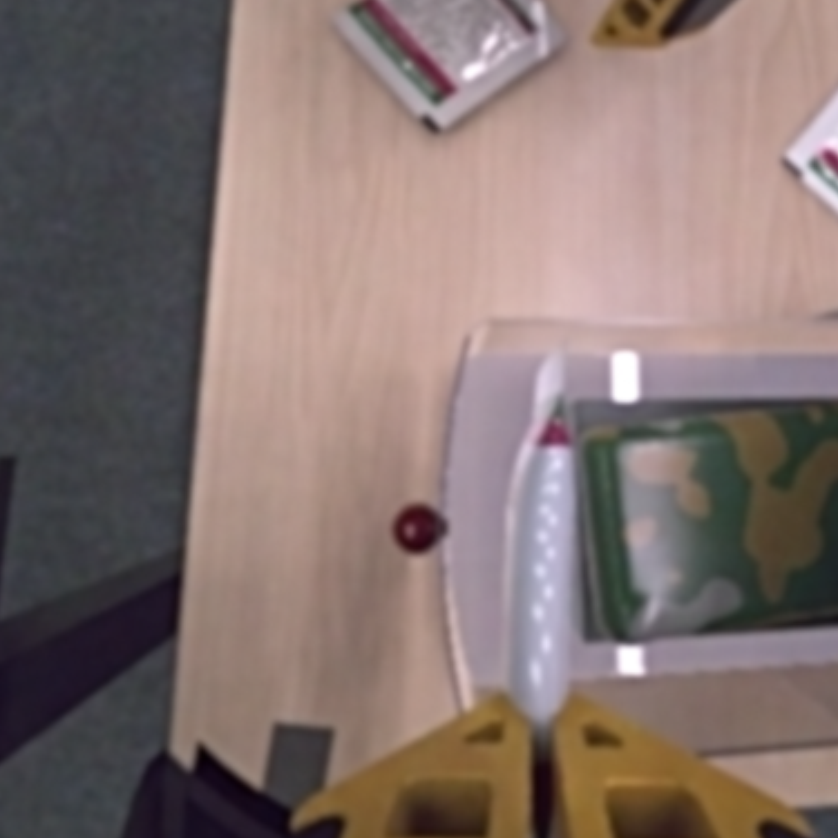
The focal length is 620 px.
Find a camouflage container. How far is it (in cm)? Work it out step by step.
Pixel: (789, 503)
Edges: (725, 415), (749, 627)
Size in pixels = √((749 - 725)² + (627 - 415)²) = 213 px
Real size ≈ 6.4 cm
Depth = focal length × real size / size in pixels = 620 × 6.4 / 213 = 18.6 cm
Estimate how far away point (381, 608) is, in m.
0.239
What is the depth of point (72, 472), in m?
0.836
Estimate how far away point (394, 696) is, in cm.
23.5
